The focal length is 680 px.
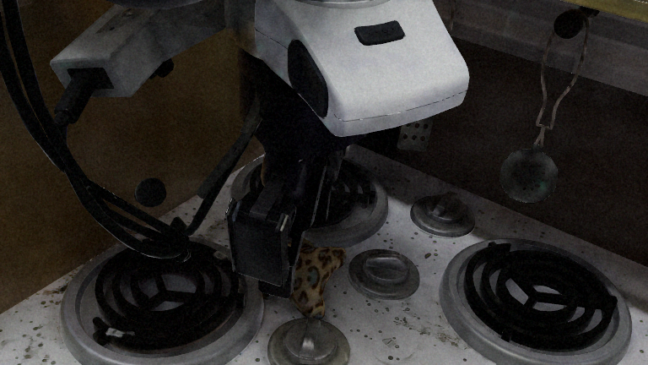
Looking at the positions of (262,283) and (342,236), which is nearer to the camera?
(262,283)

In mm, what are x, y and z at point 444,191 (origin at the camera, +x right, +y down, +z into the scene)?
(108, 8, 611)

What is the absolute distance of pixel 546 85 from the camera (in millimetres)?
527

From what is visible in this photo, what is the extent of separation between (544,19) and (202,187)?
30.0cm

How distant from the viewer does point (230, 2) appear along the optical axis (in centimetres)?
30.2

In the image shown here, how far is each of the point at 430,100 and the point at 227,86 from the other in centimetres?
31.4

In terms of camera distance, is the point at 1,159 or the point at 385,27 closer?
the point at 385,27

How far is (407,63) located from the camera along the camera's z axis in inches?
10.74

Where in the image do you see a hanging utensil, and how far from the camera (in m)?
(546, 160), 0.495 m

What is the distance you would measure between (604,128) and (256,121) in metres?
0.32

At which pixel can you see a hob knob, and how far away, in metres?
(450,202), 0.565 metres

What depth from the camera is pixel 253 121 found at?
0.30m

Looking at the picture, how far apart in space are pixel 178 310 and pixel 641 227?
0.36m

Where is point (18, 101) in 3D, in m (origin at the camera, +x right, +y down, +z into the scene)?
(-0.111, -0.029, 0.247)

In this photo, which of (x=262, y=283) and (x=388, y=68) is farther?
(x=262, y=283)

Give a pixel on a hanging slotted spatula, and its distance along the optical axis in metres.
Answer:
(412, 143), 0.543 metres

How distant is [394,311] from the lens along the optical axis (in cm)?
48.2

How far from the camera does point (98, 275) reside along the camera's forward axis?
46.6 centimetres

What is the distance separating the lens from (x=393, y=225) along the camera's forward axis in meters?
0.56

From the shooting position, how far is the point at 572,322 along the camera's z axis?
46.0 centimetres
